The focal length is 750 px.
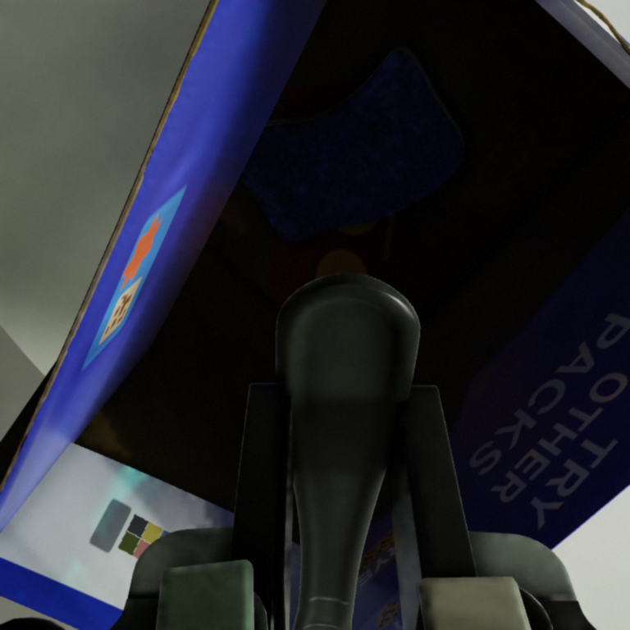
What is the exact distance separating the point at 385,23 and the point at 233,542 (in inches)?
13.02

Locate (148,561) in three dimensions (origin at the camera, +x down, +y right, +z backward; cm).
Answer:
(3.1, -2.1, -9.4)

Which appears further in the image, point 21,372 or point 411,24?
point 21,372

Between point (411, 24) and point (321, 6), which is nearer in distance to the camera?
point (321, 6)

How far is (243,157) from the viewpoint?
307 mm

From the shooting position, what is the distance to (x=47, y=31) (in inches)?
16.04

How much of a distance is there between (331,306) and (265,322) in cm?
34.3

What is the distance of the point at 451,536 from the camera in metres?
0.094

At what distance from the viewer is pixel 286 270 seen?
44.5 centimetres

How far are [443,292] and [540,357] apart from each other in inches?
5.74

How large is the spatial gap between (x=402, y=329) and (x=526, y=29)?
12.05 inches

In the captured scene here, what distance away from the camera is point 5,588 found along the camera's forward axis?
0.885 ft

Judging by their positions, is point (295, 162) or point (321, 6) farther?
point (295, 162)

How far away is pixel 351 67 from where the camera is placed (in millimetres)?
384

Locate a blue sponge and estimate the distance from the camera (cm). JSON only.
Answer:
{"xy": [326, 178], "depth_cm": 39.5}

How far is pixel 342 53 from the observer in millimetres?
382

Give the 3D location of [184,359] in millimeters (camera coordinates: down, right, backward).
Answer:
(23, -67, -384)

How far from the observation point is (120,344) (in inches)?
11.28
